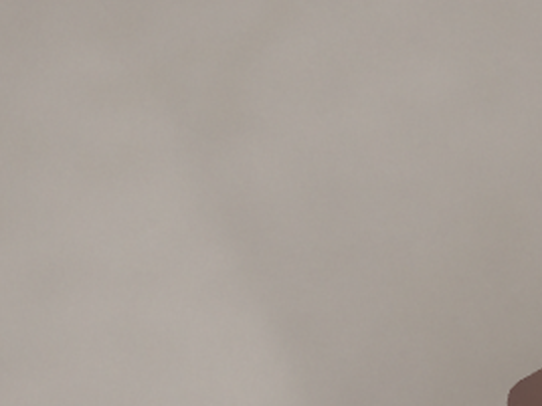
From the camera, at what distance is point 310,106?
516 mm

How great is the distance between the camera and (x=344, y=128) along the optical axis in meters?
0.51

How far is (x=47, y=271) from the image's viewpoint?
19.57 inches

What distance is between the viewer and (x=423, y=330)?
465mm

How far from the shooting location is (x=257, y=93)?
523 millimetres

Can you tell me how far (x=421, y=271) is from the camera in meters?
0.48

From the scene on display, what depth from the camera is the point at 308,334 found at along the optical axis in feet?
1.54

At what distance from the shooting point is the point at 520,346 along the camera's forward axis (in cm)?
45.7

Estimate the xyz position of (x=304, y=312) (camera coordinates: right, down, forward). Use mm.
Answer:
(9, 31, 474)

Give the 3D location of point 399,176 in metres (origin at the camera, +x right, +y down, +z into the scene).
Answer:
(0.038, -0.008, 0.496)

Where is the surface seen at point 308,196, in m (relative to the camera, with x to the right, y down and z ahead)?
(0.011, -0.002, 0.497)

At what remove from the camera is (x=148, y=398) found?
1.532 ft

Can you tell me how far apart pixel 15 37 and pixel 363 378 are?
0.17 metres
